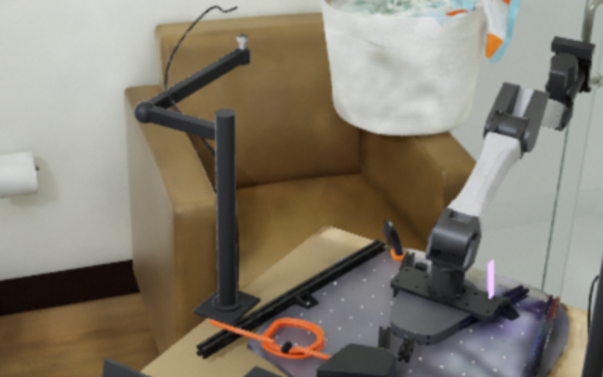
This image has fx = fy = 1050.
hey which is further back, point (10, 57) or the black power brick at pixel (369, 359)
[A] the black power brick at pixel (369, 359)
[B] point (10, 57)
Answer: [B] point (10, 57)
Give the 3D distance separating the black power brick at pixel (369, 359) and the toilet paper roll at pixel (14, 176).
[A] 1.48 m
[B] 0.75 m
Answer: [A] 1.48 m
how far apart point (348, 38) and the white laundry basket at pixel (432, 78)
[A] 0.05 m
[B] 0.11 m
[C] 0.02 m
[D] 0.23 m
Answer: [D] 0.23 m
